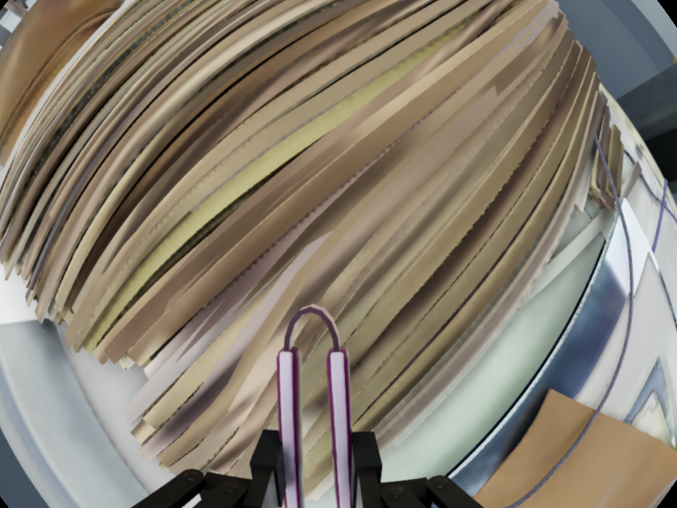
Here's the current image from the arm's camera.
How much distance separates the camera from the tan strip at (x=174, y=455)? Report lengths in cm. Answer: Around 10.0 cm.
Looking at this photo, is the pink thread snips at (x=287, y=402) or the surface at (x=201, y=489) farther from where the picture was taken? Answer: The pink thread snips at (x=287, y=402).
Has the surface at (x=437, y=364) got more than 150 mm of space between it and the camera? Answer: No.
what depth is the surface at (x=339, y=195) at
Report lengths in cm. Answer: Around 10.3 cm.
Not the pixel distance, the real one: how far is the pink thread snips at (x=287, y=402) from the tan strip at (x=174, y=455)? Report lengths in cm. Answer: Around 9.8 cm.
